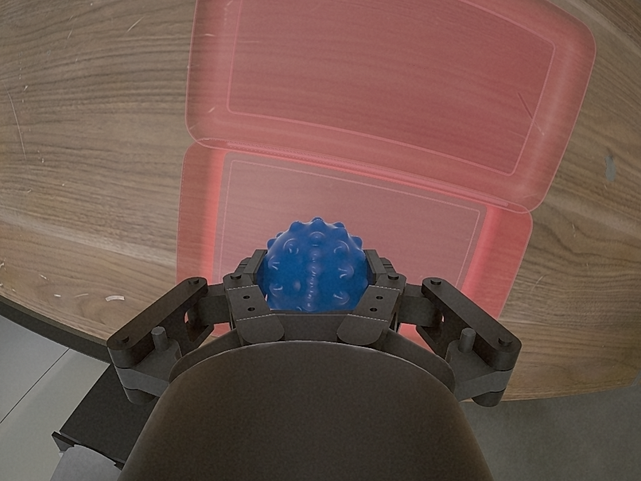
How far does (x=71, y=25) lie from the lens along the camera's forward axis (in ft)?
0.537

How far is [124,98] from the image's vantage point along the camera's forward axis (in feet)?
0.613

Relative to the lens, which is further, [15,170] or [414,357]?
[15,170]

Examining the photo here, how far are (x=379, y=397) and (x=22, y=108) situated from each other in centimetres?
33.9

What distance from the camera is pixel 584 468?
17.45 inches

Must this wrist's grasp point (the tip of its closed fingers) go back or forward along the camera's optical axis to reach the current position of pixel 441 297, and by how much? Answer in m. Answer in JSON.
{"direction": "back", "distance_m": 0.062}

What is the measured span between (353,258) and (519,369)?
0.786 feet

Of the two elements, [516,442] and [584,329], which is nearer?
[584,329]

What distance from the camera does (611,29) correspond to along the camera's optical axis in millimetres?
157

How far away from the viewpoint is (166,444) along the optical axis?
3.4 cm

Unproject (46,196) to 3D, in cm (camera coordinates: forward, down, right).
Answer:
(20.8, -3.8, -23.9)

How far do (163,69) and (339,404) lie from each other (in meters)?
0.228

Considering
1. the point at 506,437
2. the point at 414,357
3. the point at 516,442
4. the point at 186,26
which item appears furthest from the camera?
the point at 506,437

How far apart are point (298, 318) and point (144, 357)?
5.5 centimetres

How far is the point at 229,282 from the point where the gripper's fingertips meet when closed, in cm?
6.0

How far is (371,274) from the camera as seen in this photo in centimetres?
15.0

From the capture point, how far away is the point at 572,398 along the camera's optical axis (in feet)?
1.907

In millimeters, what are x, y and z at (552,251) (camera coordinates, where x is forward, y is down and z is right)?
(221, 9, 194)

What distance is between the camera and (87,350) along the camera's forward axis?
123.0 cm

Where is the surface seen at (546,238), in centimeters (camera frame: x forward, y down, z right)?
(21.8, -0.2, 18.3)

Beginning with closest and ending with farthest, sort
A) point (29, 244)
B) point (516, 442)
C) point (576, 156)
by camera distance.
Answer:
point (576, 156)
point (29, 244)
point (516, 442)

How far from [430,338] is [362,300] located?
42 millimetres

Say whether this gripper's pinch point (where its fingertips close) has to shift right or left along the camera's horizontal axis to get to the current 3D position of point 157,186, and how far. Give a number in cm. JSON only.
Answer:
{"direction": "left", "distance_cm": 11.3}

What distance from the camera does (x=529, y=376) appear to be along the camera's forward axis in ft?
0.865

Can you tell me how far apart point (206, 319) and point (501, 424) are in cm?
110.5

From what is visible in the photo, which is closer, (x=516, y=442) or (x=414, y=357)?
(x=414, y=357)

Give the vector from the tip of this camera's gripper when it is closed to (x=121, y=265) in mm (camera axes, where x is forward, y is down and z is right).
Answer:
(45, 5, -158)
